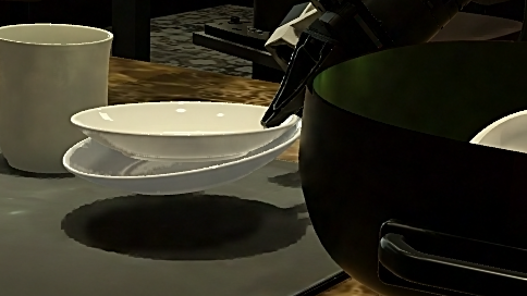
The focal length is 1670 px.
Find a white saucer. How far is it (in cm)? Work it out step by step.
Position in the image: (222, 120)
Opposite edges: (82, 131), (285, 131)
Size in the image = 285 − 82 = 203 px
Physical size ≈ 12.8 cm
Distance = focal length × physical size / size in the image = 1670 × 12.8 / 203 = 105.3 cm
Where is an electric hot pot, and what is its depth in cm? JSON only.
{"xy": [448, 242], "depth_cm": 78.4}
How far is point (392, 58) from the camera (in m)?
1.00
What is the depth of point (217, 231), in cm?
110.8
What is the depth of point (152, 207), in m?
1.15
